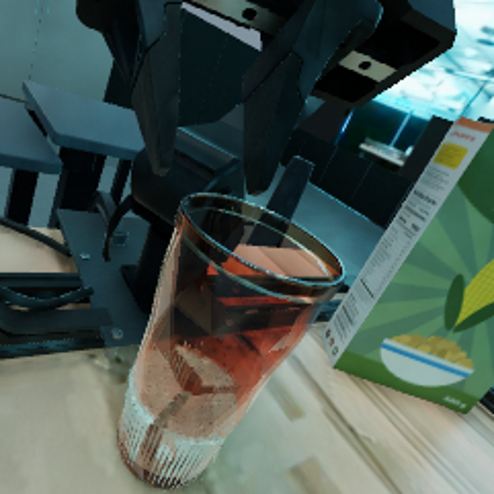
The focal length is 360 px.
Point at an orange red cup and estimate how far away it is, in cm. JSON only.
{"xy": [220, 279], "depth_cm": 14.6}
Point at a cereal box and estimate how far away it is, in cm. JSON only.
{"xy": [427, 326], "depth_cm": 35.3}
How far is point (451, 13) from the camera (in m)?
0.145
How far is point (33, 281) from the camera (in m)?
0.291
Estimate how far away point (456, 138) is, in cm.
31.0
